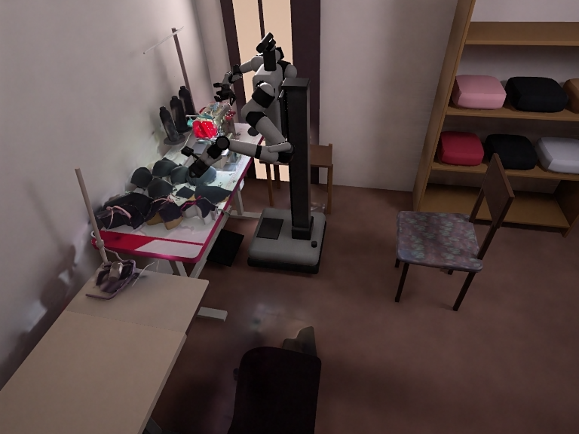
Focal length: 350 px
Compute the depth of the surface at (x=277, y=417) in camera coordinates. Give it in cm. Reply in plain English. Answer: About 142 centimeters.
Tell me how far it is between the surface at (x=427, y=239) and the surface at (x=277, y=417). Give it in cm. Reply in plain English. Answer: ~116 centimeters
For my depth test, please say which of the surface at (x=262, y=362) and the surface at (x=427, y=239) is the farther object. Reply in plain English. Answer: The surface at (x=427, y=239) lies farther out.
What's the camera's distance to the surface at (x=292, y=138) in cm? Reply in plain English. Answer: I'd say 188 centimeters.
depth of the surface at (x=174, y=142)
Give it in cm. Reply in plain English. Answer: 204 centimeters, roughly.
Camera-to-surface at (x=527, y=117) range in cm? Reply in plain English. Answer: About 202 centimeters.
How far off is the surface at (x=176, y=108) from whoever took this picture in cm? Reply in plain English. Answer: The surface at (x=176, y=108) sits about 204 centimeters away.
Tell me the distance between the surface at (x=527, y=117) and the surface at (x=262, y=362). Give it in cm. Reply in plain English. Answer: Straight line: 198 centimeters.
